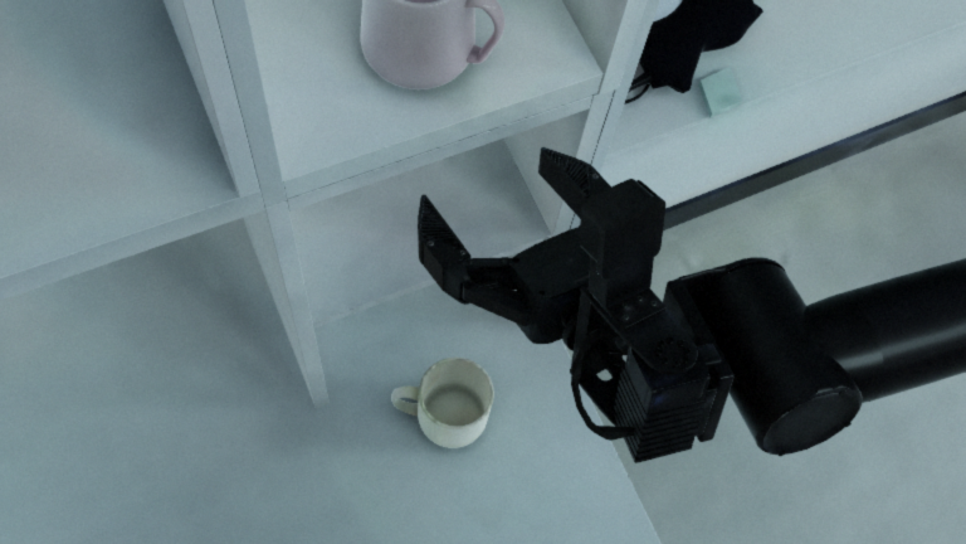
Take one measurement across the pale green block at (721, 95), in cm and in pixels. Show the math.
Physical size ≈ 7.1 cm
Endpoints: (713, 74), (727, 110)
Apparent size = √((727 − 713)² + (110 − 74)²) = 39 px
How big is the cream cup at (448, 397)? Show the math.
Physical size ≈ 9.7 cm
Endpoints: (424, 372), (482, 431)
Apparent size = √((482 − 424)² + (431 − 372)²) = 83 px
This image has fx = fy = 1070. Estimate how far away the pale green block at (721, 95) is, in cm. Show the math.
Depth = focal length × physical size ÷ apparent size = 1070 × 7.1 ÷ 39 = 194.8 cm
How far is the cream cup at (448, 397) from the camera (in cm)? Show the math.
Depth = focal length × physical size ÷ apparent size = 1070 × 9.7 ÷ 83 = 125.0 cm
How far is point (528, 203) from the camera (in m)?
1.09
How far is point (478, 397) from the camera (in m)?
1.25
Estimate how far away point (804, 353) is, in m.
0.70
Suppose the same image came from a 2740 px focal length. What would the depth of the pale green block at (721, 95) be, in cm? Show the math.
Depth = focal length × physical size ÷ apparent size = 2740 × 7.1 ÷ 39 = 498.8 cm
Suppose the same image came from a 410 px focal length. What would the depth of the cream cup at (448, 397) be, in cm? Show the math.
Depth = focal length × physical size ÷ apparent size = 410 × 9.7 ÷ 83 = 47.9 cm
